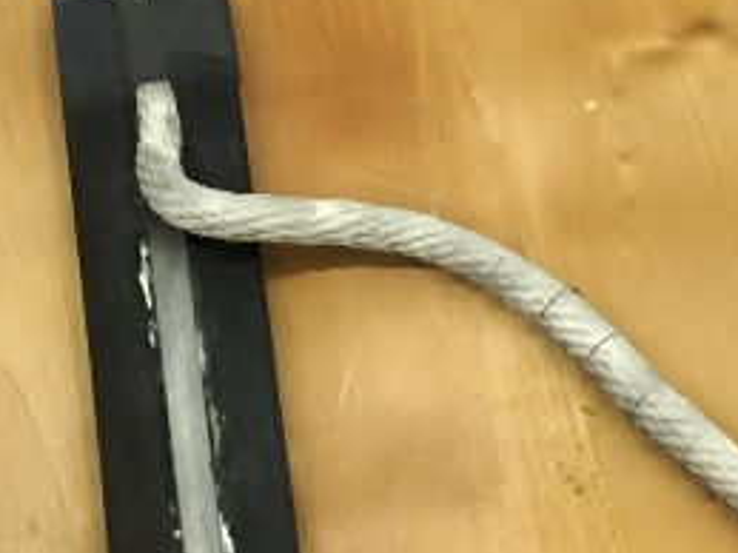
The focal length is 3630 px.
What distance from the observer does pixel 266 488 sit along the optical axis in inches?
51.24

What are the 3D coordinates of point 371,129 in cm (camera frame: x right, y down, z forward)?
(0.1, -5.7, 140.2)

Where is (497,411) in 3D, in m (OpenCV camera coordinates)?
(0.047, 0.050, 1.337)

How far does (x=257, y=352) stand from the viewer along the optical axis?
1331mm

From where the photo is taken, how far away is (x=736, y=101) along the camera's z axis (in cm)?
140.4

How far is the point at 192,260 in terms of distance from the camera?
135.3cm

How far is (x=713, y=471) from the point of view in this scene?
130.4 centimetres

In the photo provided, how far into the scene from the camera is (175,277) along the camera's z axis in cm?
136.4

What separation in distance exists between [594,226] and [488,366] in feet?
0.24

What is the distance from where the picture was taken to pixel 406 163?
139.4 cm

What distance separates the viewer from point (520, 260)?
1350mm
